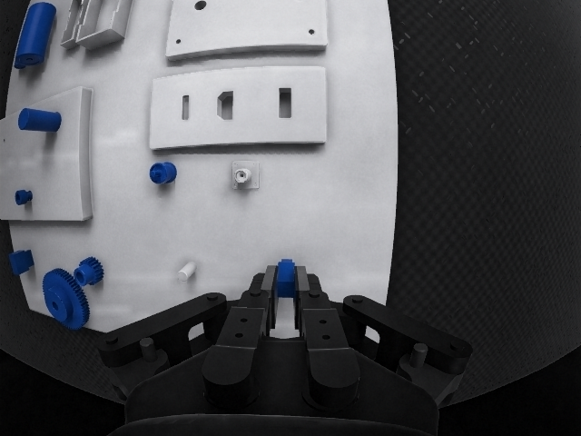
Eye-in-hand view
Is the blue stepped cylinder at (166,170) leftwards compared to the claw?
yes
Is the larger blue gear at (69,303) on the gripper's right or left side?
left
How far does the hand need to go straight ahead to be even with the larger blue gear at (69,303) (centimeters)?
1.8 centimeters
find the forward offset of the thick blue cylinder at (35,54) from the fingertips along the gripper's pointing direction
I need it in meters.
0.009 meters
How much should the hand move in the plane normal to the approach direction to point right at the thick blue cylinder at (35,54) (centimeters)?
22.7 centimeters to the left and 18.8 centimeters up
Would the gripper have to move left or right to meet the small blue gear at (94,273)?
left
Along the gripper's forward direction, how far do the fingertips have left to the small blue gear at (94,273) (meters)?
0.020 meters
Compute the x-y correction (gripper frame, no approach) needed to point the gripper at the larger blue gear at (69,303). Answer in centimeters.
20.0 centimeters to the left and 4.3 centimeters down
